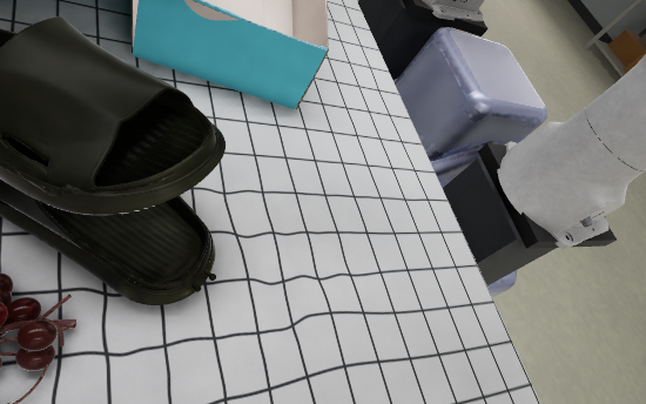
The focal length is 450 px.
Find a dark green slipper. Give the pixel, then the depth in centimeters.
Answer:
[25, 95], 28.1 centimeters

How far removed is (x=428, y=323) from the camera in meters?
0.483

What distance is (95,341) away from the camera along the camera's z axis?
0.333 m

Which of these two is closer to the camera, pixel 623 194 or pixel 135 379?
pixel 135 379

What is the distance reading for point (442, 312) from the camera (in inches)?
19.68

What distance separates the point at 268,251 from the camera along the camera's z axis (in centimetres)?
44.0

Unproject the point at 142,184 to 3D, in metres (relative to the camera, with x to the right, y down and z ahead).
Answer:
(-0.112, -0.011, 0.284)

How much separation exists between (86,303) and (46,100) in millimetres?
152

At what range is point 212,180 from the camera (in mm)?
454

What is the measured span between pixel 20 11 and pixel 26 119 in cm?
25.4

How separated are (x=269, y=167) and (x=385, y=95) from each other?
265 mm

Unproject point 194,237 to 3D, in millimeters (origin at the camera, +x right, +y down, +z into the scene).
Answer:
(-109, 30, 388)

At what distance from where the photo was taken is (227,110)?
514 millimetres

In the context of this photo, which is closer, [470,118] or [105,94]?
[105,94]

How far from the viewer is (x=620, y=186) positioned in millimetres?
597

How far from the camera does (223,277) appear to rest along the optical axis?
0.405 meters

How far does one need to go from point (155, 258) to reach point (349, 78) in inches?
16.06
